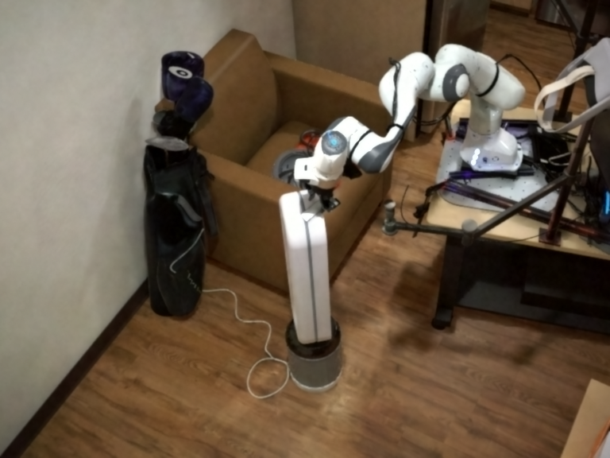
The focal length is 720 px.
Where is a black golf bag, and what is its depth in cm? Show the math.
Location: (167, 255)
Opposite edges: (143, 230), (218, 229)
Size in the image = √((218 − 143)² + (230 − 229)²) = 75 px
Actual size ≈ 30.4 cm
Depth = focal length × actual size / size in the image = 720 × 30.4 / 75 = 291.8 cm
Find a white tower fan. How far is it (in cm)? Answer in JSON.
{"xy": [311, 285], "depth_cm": 238.1}
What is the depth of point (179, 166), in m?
2.736
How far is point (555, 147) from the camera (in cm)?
265.1
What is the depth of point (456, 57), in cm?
216.6
